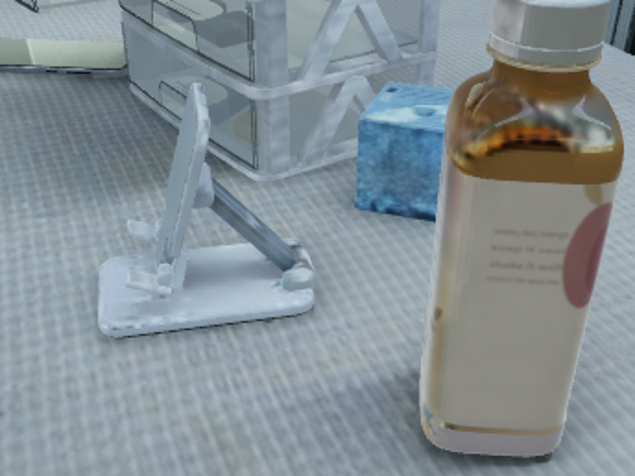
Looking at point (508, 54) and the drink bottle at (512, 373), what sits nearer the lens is point (508, 54).
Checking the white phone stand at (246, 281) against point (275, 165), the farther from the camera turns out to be point (275, 165).
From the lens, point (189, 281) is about 0.428 metres away.
